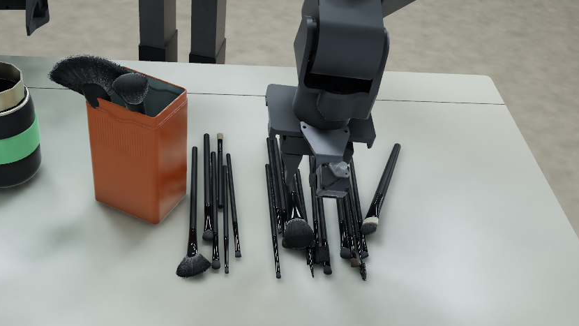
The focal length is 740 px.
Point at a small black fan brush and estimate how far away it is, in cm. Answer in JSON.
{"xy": [188, 266], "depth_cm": 74.9}
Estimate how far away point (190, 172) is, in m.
0.868
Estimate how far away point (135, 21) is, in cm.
259.3
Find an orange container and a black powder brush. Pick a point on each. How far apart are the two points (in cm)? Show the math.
Orange container: at (138, 179), depth ~ 76.1 cm
Black powder brush: at (298, 224), depth ~ 79.6 cm
Difference across the image ~ 17.2 cm
Depth difference = 79.6 - 76.1 = 3.5 cm
Straight-line distance = sqrt(difference across the image**2 + depth difference**2) = sqrt(17.2**2 + 3.5**2) = 17.6 cm
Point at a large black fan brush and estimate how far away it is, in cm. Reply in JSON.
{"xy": [72, 70], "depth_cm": 70.5}
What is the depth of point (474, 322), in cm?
74.3
